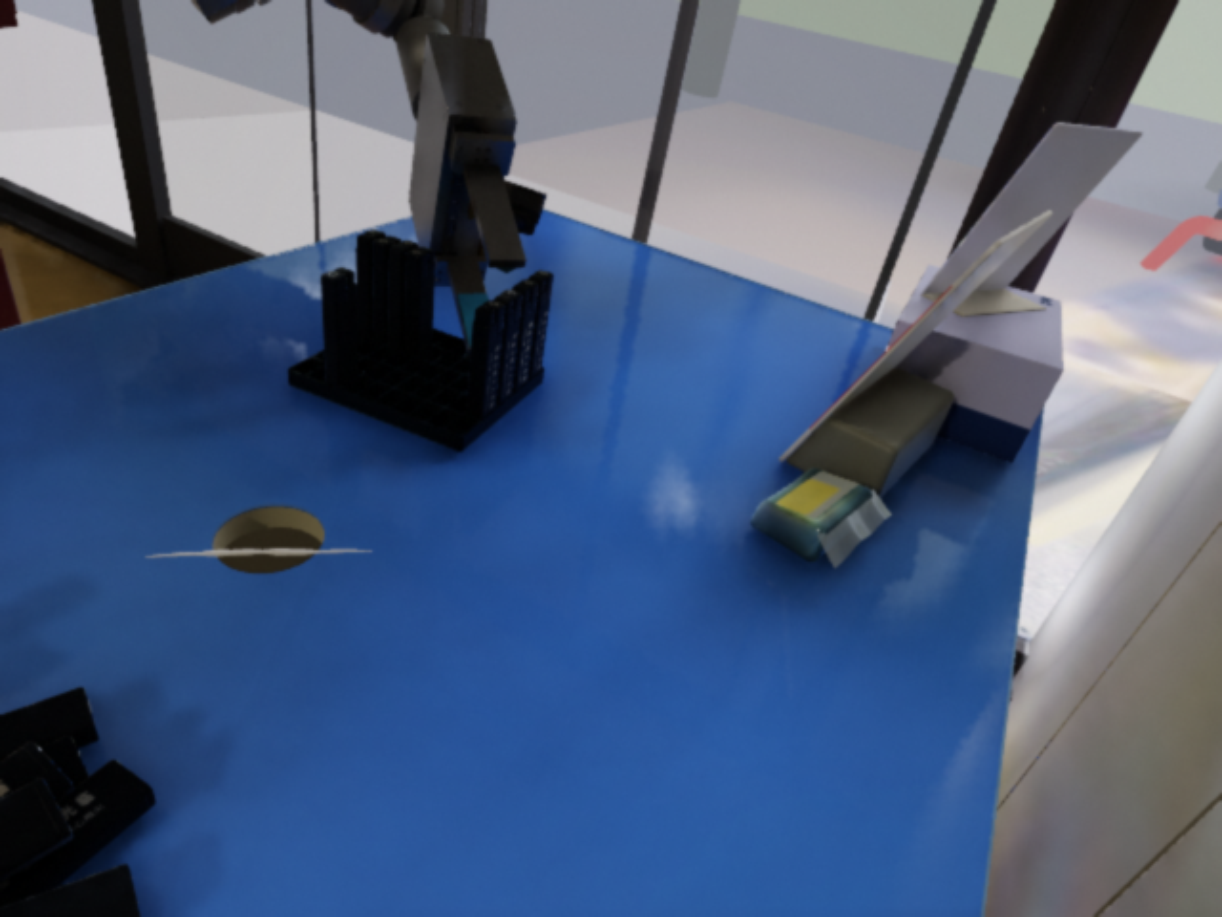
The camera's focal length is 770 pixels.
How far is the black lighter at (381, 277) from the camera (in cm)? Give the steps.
Actual size ~ 6.8 cm
Opposite edges: (374, 336), (387, 237)
Size in pixels = sqrt((387 - 374)**2 + (336 - 237)**2) = 100 px
Distance = focal length * actual size / size in pixels = 770 * 6.8 / 100 = 52.4 cm
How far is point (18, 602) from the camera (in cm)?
31.8
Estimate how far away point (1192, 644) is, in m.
0.93
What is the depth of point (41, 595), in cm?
32.3
